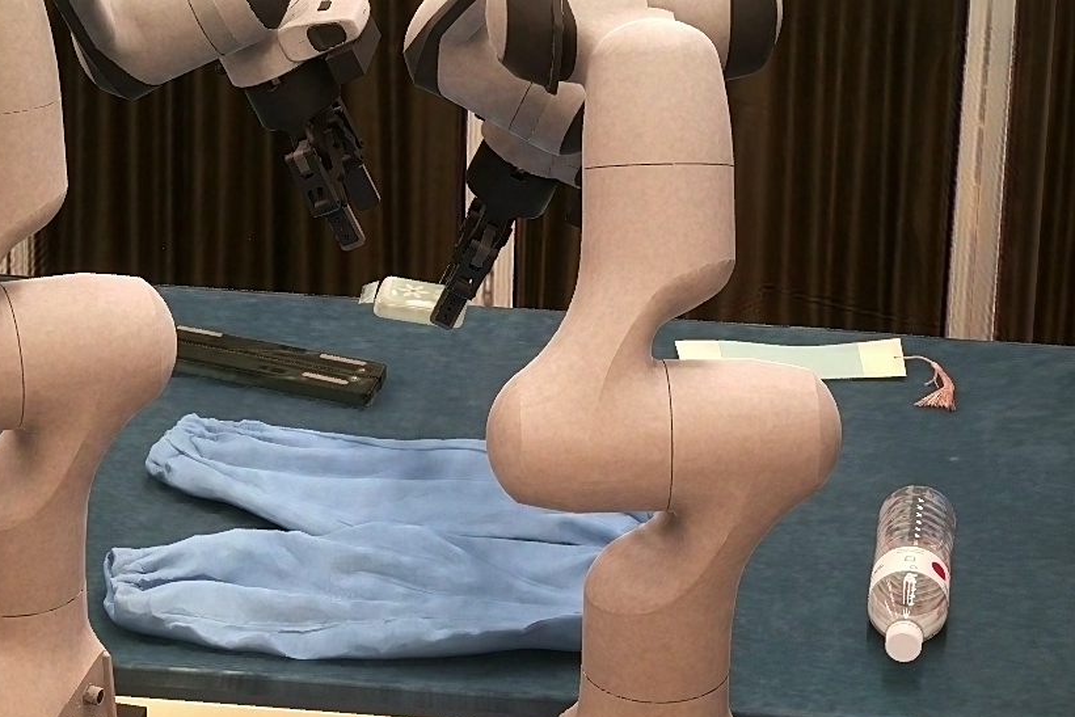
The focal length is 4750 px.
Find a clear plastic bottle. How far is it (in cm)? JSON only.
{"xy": [917, 597], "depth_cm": 383.6}
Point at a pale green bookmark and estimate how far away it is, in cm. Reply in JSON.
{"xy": [848, 358], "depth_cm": 433.2}
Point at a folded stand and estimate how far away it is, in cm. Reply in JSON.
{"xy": [275, 359], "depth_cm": 429.1}
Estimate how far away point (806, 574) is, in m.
3.980
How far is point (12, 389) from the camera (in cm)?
350.7
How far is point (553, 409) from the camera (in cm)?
339.9
